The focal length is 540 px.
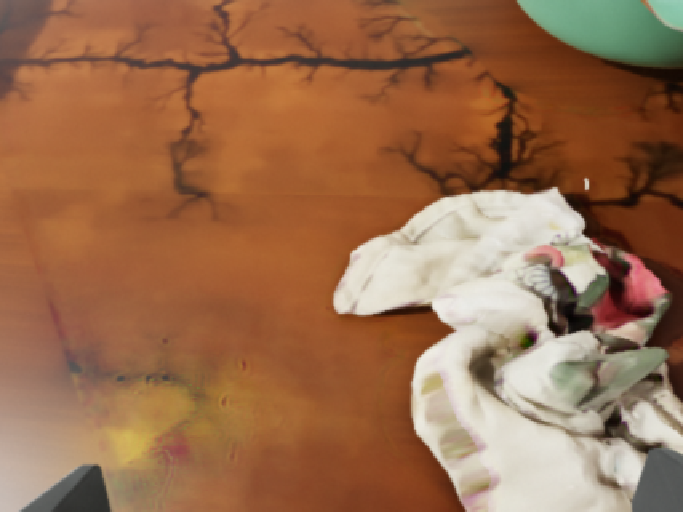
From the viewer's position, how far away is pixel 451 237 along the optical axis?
376 millimetres

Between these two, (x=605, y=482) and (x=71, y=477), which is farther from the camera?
(x=605, y=482)

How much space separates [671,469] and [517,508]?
22.1 cm

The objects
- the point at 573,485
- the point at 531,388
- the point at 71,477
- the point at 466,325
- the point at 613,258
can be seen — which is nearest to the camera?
the point at 71,477

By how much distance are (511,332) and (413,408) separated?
0.237 ft

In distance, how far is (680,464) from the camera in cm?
8.2

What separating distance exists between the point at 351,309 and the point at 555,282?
4.96 inches

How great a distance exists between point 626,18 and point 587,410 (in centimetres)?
24.3

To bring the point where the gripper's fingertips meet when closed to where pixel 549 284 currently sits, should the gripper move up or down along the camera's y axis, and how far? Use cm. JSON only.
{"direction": "up", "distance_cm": 2.2}

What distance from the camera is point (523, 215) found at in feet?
1.191

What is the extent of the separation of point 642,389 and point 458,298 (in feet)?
0.363

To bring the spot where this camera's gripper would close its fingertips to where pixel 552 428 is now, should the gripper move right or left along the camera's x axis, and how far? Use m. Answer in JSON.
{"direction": "right", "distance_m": 0.097}

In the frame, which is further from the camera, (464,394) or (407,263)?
(407,263)

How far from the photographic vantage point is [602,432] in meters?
0.271

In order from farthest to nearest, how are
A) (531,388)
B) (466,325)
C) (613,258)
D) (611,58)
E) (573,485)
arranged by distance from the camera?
(611,58) → (613,258) → (466,325) → (531,388) → (573,485)

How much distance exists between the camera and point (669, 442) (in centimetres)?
28.2

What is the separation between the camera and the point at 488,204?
38.4 centimetres

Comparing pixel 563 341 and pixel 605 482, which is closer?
pixel 605 482

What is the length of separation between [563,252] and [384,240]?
0.107 metres

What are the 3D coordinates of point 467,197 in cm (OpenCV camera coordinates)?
(8.9, -4.1, 38.4)

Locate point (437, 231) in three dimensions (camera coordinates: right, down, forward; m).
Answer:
(0.067, -0.017, 0.381)

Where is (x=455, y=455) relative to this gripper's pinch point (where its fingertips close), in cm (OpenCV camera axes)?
(5.6, 6.8, 20.1)

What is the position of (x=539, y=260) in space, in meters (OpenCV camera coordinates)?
(0.116, 0.002, 0.321)

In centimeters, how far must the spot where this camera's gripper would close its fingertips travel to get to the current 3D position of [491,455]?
20.6

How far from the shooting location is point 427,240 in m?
0.375

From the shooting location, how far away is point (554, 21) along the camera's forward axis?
39.3cm

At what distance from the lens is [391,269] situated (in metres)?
0.352
